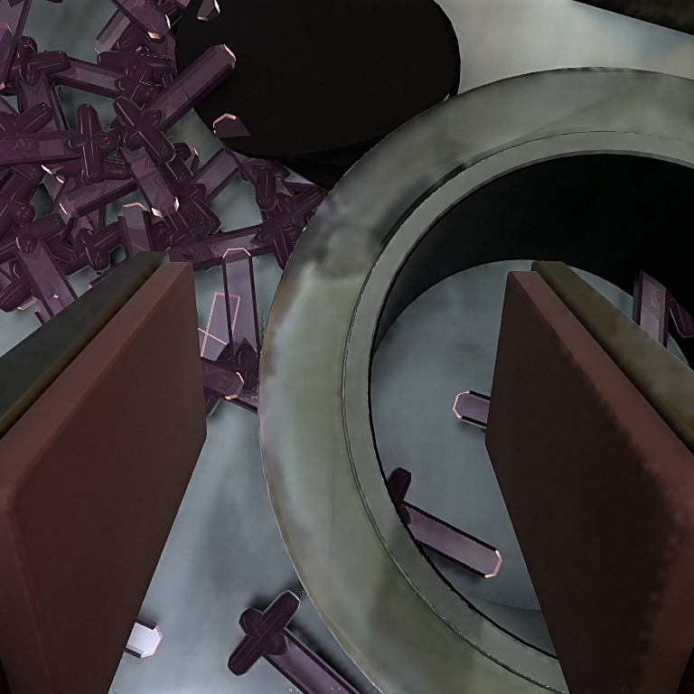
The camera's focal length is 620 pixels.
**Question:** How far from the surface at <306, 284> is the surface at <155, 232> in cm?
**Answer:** approximately 6.0 cm

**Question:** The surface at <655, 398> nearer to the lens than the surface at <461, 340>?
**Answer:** yes

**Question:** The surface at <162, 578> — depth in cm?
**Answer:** approximately 12.7 cm

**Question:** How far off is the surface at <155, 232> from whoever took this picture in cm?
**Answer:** approximately 13.7 cm

